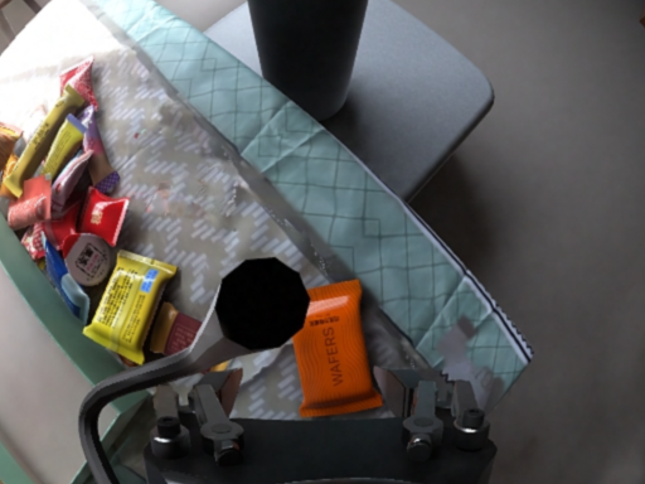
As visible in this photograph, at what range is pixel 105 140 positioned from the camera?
269 millimetres

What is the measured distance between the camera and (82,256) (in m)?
0.232

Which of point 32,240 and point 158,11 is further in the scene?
point 158,11

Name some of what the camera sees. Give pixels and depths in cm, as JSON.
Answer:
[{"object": "long salmon pink packet", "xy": [39, 198], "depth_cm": 22.4}, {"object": "yellow snack packet", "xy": [134, 282], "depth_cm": 23.7}, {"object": "orange biscuit packet", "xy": [334, 345], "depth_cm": 24.2}, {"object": "white lid jelly cup", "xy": [83, 247], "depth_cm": 23.4}, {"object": "stool", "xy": [0, 18], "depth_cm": 41.5}]

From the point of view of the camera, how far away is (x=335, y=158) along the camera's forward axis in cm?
27.9

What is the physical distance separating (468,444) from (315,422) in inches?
1.78

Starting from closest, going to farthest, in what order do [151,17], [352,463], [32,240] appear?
1. [352,463]
2. [32,240]
3. [151,17]

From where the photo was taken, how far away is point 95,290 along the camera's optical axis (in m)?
0.253

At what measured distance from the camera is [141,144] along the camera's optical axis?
0.886ft

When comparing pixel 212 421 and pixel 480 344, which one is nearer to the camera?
pixel 212 421

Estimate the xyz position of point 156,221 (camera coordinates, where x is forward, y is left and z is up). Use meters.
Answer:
(0.263, 0.141, 0.019)

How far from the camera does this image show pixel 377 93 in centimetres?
50.2

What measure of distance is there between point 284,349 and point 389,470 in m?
0.201

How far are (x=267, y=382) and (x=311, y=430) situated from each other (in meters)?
0.184

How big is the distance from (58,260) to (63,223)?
0.034 metres

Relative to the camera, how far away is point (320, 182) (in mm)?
275

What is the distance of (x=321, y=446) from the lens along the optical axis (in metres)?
0.076

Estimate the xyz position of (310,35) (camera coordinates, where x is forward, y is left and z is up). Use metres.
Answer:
(0.289, 0.008, 0.203)
